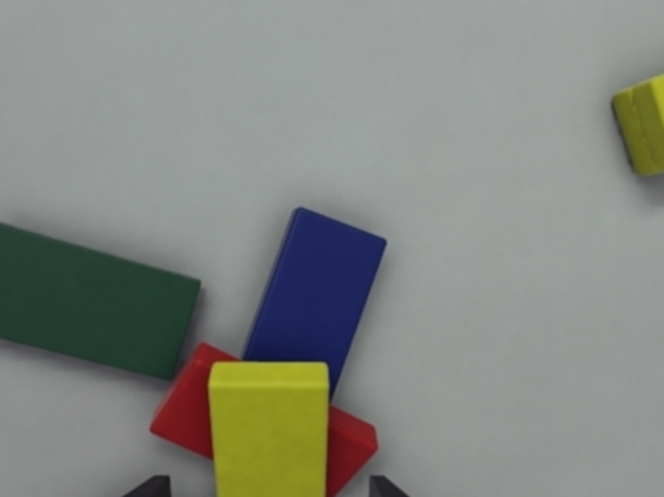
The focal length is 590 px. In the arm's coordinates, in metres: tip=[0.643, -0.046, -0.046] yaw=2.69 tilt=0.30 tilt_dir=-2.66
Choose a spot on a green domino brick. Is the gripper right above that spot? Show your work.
Green domino brick: pixel (50, 283)
Going straight down, the gripper lands at: (268, 487)
Error right in the picture ≈ -0.041 m
Error up in the picture ≈ 0.039 m
Picture right, in the arm's axes = (cos(yaw), sin(yaw)) = (cos(2.69), sin(2.69)) = (-0.900, 0.436)
Picture up, in the arm's axes = (-sin(yaw), cos(yaw)) = (-0.436, -0.900)
Move = error right × picture right + error up × picture up = -0.041 × (-0.900, 0.436) + 0.039 × (-0.436, -0.900) = (0.020, -0.053) m
Goal = tip + move = (0.643, -0.046) + (0.020, -0.053) = (0.663, -0.099) m
Distance to move = √(0.020² + (-0.053)²) = 0.057 m
Lined up (within 0.02 m)? 0.057 ≥ 0.02, so no
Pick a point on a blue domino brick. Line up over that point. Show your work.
Blue domino brick: pixel (308, 299)
Going straight down, the gripper lands at: (268, 487)
Error right in the picture ≈ 0.010 m
Error up in the picture ≈ 0.035 m
Picture right, in the arm's axes = (cos(yaw), sin(yaw)) = (cos(2.69), sin(2.69)) = (-0.900, 0.436)
Picture up, in the arm's axes = (-sin(yaw), cos(yaw)) = (-0.436, -0.900)
Move = error right × picture right + error up × picture up = 0.010 × (-0.900, 0.436) + 0.035 × (-0.436, -0.900) = (-0.024, -0.027) m
Goal = tip + move = (0.643, -0.046) + (-0.024, -0.027) = (0.619, -0.073) m
Distance to move = √((-0.024)² + (-0.027)²) = 0.036 m
Already lined up (within 0.02 m)? 0.036 ≥ 0.02, so no
